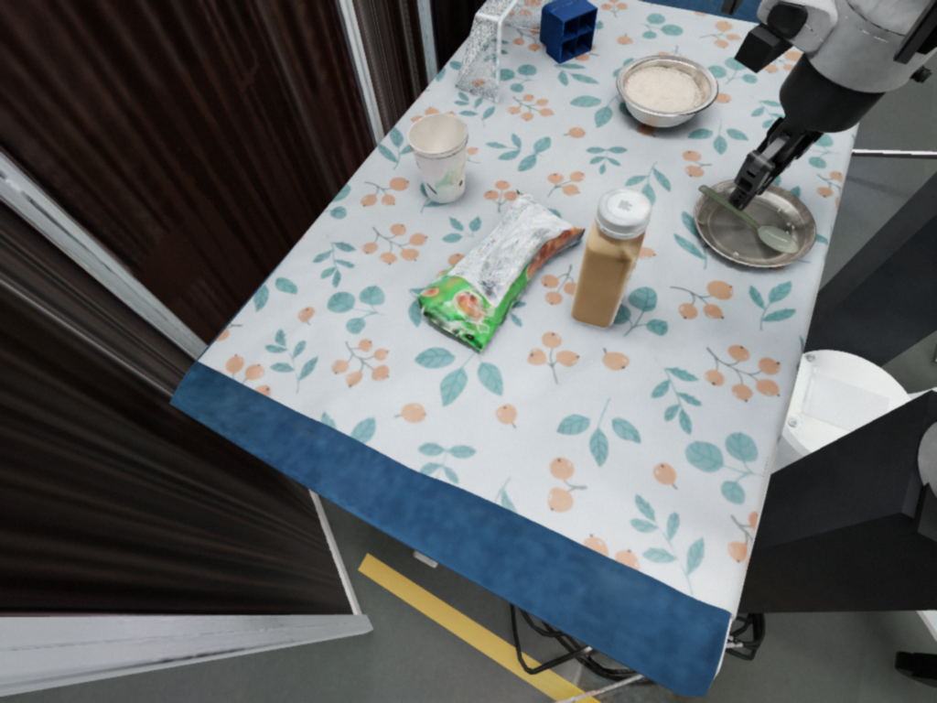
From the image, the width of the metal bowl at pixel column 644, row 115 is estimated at 124 millimeters.
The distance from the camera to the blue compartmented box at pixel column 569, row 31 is 760 millimeters.
